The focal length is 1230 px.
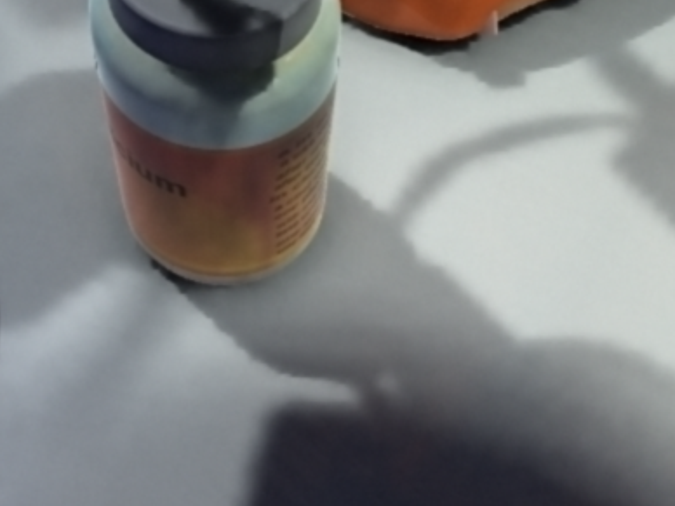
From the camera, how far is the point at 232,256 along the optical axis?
293mm

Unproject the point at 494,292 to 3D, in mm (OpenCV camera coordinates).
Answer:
(41, 10, 315)

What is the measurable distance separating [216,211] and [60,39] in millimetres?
98

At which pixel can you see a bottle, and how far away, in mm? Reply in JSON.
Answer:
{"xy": [230, 173], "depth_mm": 260}

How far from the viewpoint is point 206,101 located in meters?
0.238

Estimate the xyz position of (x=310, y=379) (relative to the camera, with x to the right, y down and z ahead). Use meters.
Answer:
(-0.007, 0.031, 0.301)

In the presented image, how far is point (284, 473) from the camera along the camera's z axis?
289mm

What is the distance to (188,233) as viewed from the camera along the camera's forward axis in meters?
0.285

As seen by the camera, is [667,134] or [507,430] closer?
[507,430]

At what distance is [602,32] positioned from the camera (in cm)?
35.6

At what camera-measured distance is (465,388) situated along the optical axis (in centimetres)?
30.2

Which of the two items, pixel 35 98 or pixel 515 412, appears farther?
pixel 35 98

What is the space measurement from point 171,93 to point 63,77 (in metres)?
0.109

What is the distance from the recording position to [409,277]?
1.035 ft

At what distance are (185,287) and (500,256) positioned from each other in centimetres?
8.2

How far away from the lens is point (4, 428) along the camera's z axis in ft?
0.954

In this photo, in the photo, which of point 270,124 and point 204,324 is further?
point 204,324

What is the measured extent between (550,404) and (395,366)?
40 mm
